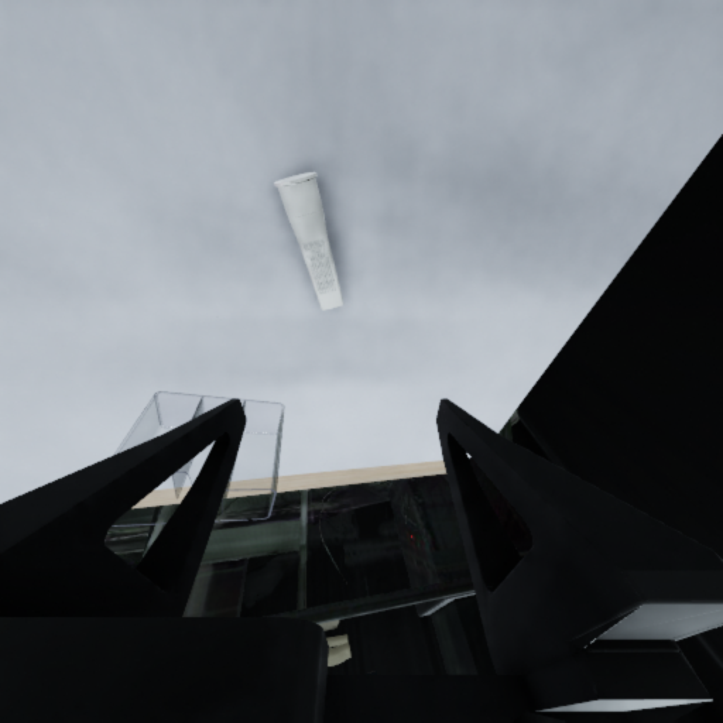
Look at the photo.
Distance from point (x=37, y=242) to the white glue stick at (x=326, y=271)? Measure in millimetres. About 188 mm
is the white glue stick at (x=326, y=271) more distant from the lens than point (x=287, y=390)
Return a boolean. False
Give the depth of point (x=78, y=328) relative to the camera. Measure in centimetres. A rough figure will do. About 20 cm
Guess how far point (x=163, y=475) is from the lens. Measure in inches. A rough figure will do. About 3 in
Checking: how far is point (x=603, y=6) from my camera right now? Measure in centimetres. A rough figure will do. About 14 cm
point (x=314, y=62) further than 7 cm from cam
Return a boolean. True
